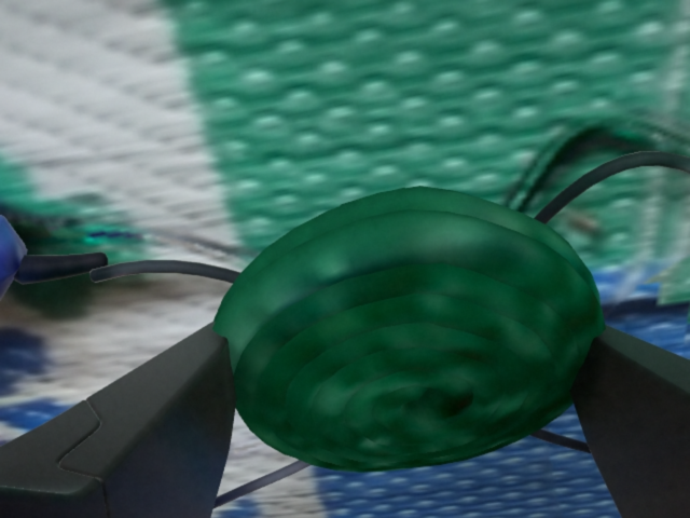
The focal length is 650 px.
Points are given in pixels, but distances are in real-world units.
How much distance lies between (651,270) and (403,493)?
0.409 ft

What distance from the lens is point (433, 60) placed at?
0.467ft

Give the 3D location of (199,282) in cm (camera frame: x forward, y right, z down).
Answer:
(18.1, -4.1, 0.6)

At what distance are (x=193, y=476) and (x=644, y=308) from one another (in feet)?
0.485

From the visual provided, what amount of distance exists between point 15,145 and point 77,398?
92 millimetres

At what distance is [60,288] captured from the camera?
0.600ft

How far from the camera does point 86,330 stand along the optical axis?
19.3 cm

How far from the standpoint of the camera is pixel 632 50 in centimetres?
14.1

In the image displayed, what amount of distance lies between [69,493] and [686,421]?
0.225 feet

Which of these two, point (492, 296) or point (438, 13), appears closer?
point (492, 296)

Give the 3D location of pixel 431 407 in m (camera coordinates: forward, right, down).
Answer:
(0.107, 0.014, 0.025)

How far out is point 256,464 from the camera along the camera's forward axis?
0.234m

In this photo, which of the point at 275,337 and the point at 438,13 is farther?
the point at 438,13

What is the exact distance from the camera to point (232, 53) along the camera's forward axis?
0.464ft

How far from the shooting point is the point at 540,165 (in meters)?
0.158

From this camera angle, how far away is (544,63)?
0.468 ft

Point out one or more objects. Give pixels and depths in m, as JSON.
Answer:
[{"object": "dark green disc", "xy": [458, 373], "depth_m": 0.098}, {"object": "black power cord", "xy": [585, 183], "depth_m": 0.148}]

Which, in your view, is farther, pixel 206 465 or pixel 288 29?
pixel 288 29
